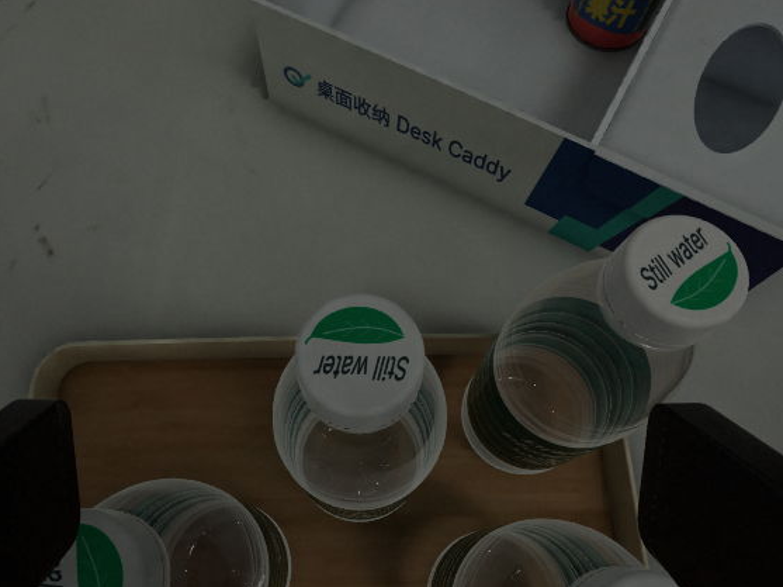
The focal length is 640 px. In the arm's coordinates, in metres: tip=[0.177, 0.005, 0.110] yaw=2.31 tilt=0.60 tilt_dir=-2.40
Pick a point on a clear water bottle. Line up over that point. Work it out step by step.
Clear water bottle: at (544, 368)
Spot straight below the gripper: (359, 488)
Gap right in the picture ≈ 0.059 m
Gap up in the picture ≈ 0.037 m
Picture right, in the arm's axes = (cos(yaw), sin(yaw)) = (cos(2.31), sin(2.31)) = (-0.674, 0.739)
Picture up, in the arm's axes = (-sin(yaw), cos(yaw)) = (-0.739, -0.674)
Move = gap right * picture right + gap up * picture up = 0.059 * (-0.674, 0.739) + 0.037 * (-0.739, -0.674) = (-0.067, 0.019) m
Target = tip + move = (0.177, 0.005) + (-0.067, 0.019) = (0.110, 0.024) m
Distance to move = sqrt((-0.067)^2 + 0.019^2) = 0.070 m
Lined up to begin with (within 0.02 m)? 0.070 >= 0.02, so no
